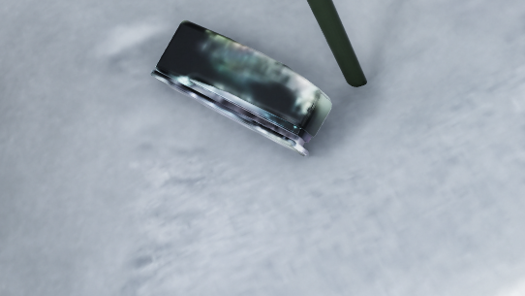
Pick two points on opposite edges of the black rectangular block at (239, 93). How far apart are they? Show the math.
True span ≈ 6.0 cm
Endpoints: (227, 117), (260, 52)
Span in pixels = √((260 - 227)² + (117 - 52)²) = 73 px
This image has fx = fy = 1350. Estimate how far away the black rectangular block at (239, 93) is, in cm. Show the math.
Depth = focal length × true span / span in pixels = 1350 × 6.0 / 73 = 111.0 cm
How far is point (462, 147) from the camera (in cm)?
104.5
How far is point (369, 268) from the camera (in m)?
1.028
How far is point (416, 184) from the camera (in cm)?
104.5
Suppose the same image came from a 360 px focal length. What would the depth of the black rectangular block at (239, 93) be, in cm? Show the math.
Depth = focal length × true span / span in pixels = 360 × 6.0 / 73 = 29.6 cm
